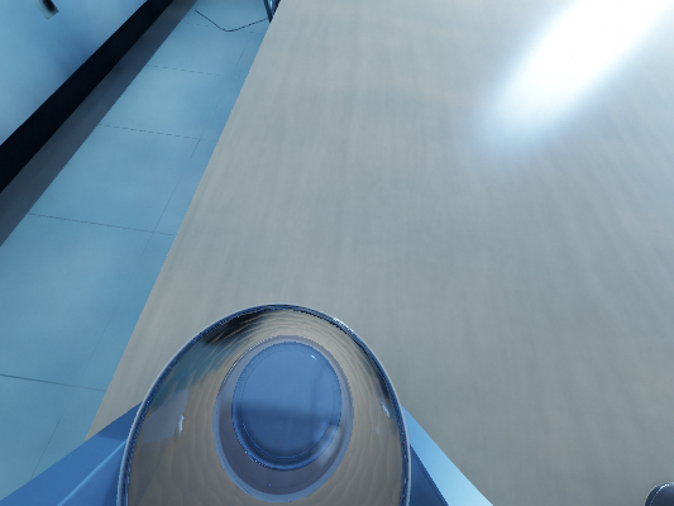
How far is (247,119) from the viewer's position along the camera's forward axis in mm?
270

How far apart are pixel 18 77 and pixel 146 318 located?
5.788ft

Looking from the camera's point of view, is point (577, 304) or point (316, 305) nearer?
point (316, 305)

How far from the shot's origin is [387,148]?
28.1cm

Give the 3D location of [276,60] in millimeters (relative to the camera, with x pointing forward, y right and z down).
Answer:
(330, -93, -279)

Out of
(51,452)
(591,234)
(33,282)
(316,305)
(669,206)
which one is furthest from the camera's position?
(33,282)

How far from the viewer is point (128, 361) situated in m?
0.151

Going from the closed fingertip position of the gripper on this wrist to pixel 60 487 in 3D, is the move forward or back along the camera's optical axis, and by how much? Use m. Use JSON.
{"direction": "back", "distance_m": 0.051}

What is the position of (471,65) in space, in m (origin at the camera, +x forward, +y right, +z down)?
(0.387, 0.200, -0.291)

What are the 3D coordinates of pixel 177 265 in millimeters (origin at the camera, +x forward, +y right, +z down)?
(185, -138, 10)

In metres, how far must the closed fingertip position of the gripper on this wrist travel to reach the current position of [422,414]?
0.123

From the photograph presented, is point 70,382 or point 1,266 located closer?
point 70,382

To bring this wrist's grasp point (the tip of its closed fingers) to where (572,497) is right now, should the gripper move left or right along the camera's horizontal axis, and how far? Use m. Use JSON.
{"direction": "right", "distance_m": 0.169}

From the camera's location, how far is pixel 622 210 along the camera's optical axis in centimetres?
28.8

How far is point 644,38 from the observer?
1.647 ft

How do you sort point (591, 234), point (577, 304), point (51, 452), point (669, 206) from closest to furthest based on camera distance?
point (577, 304) → point (591, 234) → point (669, 206) → point (51, 452)

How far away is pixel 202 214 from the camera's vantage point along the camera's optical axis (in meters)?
0.208

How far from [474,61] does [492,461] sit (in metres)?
0.506

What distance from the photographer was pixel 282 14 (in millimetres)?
389

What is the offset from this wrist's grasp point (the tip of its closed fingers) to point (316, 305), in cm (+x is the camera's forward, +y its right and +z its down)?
(9.4, 0.4, -1.3)

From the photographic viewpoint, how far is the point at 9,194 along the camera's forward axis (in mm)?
917

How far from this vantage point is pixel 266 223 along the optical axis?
21.5 cm

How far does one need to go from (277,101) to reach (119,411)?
0.340 metres

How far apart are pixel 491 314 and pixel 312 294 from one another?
150 mm

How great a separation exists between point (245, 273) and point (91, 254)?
1.169 m

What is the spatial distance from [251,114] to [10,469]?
120.9 centimetres

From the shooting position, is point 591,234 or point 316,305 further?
point 591,234
